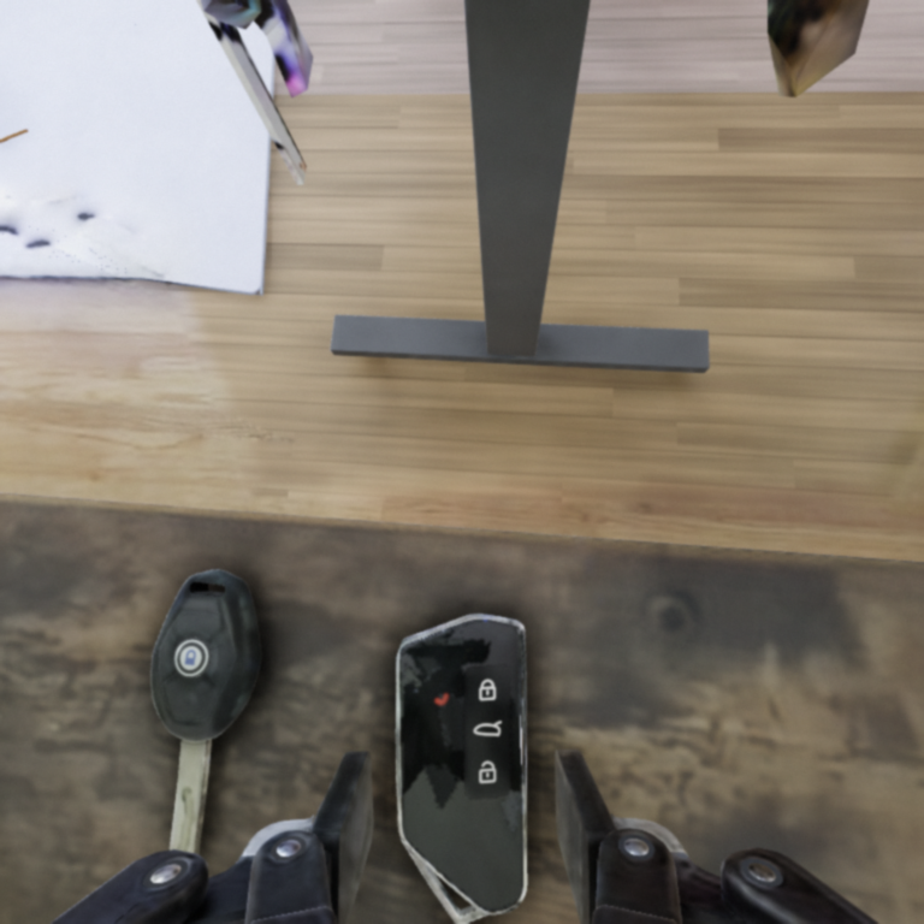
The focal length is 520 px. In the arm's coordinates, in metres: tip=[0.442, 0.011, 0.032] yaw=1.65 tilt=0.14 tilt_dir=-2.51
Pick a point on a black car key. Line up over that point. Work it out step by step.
Black car key: pixel (195, 692)
Going straight down, the gripper lands at: (464, 777)
Offset right in the image ≈ -0.079 m
Offset up in the image ≈ 0.019 m
Image right, in the arm's axes = (cos(yaw), sin(yaw)) = (cos(1.65), sin(1.65)) = (-0.079, 0.997)
Image up, in the arm's axes = (-sin(yaw), cos(yaw)) = (-0.997, -0.079)
Move = offset right × image right + offset up × image up = -0.079 × (-0.079, 0.997) + 0.019 × (-0.997, -0.079) = (-0.013, -0.080) m
New position = tip + move = (0.442, 0.011) + (-0.013, -0.080) = (0.429, -0.069) m
Length of the move = √((-0.013)² + (-0.080)²) = 0.081 m
Lined up before moving (within 0.02 m)? 0.081 ≥ 0.02, so no
